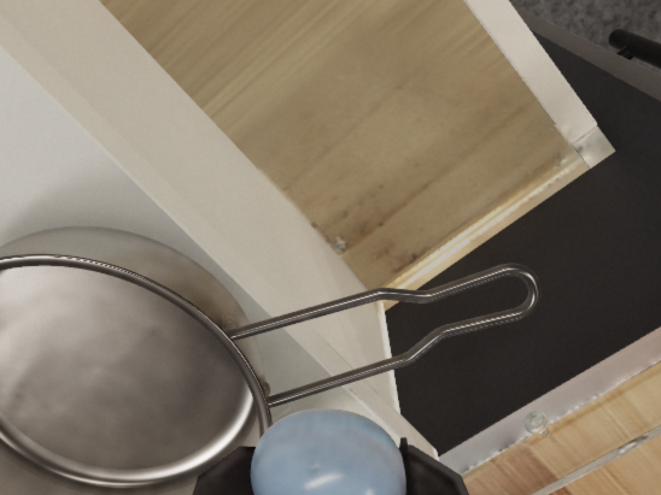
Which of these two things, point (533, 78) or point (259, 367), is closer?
point (259, 367)

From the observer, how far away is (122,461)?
0.206 metres

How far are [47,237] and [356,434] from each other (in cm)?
10.0

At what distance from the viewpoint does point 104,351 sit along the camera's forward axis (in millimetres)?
188

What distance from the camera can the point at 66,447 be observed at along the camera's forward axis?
20.4cm

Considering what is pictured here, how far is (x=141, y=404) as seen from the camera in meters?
0.197

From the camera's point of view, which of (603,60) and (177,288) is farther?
(603,60)

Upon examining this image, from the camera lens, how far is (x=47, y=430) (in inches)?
7.90

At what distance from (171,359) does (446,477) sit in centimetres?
10.6

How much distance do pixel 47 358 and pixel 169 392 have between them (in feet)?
0.116

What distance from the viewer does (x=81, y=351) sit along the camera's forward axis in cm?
18.8

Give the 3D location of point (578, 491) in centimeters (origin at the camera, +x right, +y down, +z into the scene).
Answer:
(7.4, 7.4, 21.3)

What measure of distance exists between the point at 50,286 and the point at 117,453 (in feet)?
0.193

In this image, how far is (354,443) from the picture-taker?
0.099 metres

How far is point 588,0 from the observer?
72.2 cm

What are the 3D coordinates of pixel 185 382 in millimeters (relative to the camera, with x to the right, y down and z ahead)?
(-41, 38, 193)

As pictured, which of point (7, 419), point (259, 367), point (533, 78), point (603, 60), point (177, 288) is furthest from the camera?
point (603, 60)
